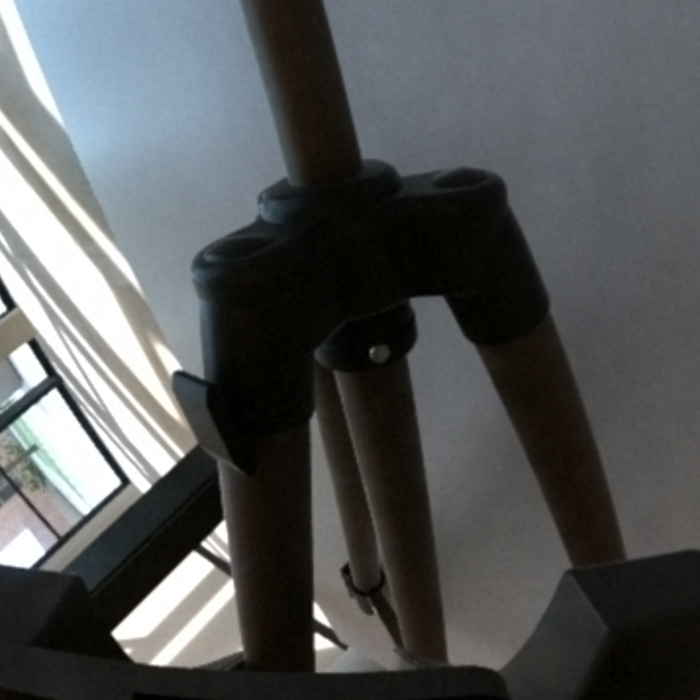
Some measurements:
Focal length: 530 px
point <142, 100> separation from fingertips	238 mm
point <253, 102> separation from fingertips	189 mm
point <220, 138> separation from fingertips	195 mm
